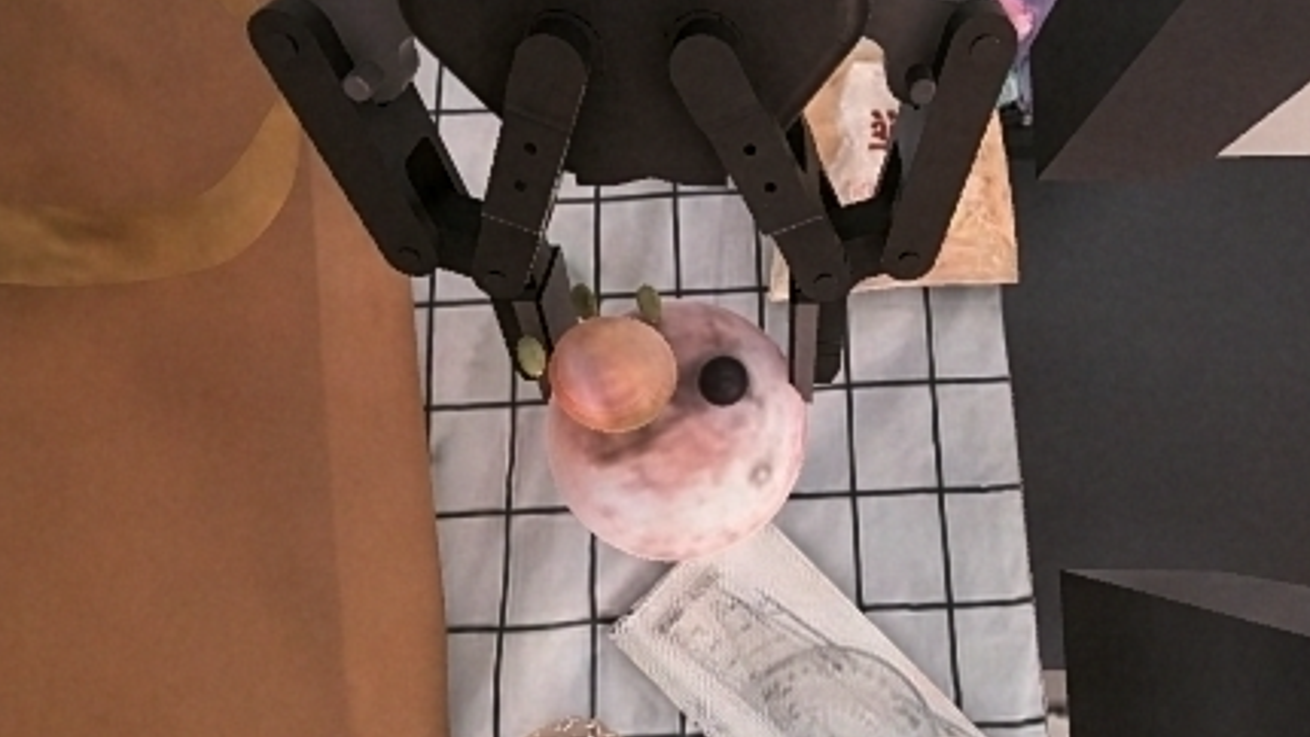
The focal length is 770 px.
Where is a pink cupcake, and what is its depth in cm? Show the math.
Pixel: (705, 424)
Opposite edges: (635, 554), (707, 301)
Size in the image = √((707 - 635)² + (554 - 301)²) = 263 px
Real size ≈ 6.6 cm
Depth = focal length · real size / size in the image = 770 · 6.6 / 263 = 19.3 cm
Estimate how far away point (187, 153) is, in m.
0.239
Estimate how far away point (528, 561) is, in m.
0.333
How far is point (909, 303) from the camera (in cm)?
35.6
